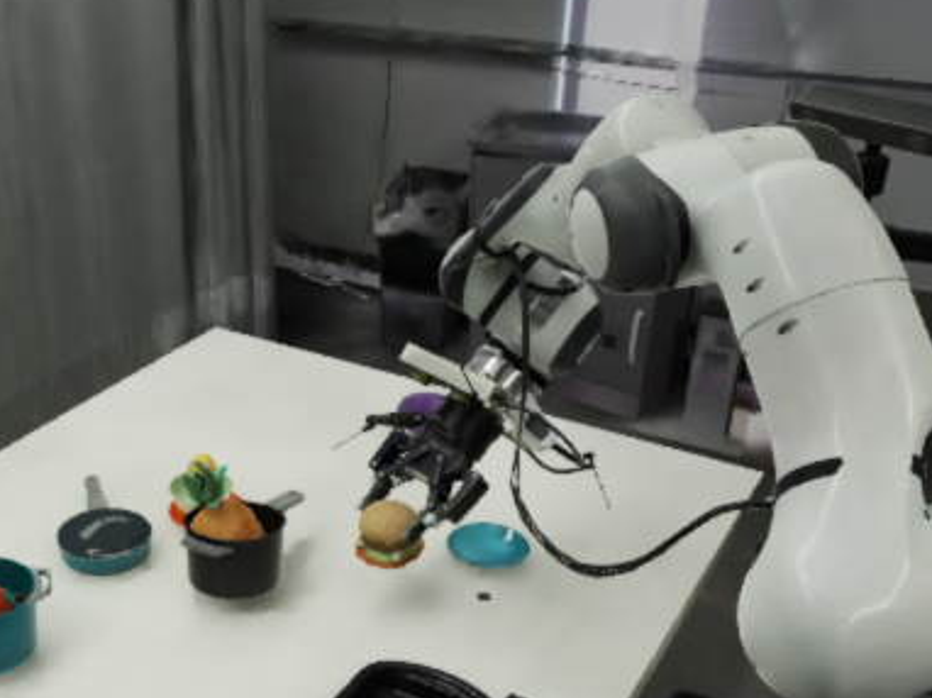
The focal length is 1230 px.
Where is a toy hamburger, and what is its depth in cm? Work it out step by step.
Position in the image: (386, 518)
Edge pixels: (389, 500), (389, 568)
Size in pixels = 568 - 500 = 68 px
Real size ≈ 7.5 cm
Distance from the camera = focal length × real size / size in pixels = 1230 × 7.5 / 68 = 135.7 cm
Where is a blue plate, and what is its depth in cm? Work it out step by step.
Position in the image: (486, 543)
Edge pixels: (447, 545), (529, 545)
Size in pixels = 529 - 447 = 82 px
Real size ≈ 10.0 cm
Distance from the camera = focal length × real size / size in pixels = 1230 × 10.0 / 82 = 150.0 cm
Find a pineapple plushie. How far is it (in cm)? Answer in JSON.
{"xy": [213, 506], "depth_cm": 136.6}
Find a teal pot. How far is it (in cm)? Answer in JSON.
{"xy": [10, 645], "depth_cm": 128.1}
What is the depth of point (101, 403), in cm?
185.2
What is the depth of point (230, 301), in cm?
319.6
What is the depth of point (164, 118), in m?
2.76
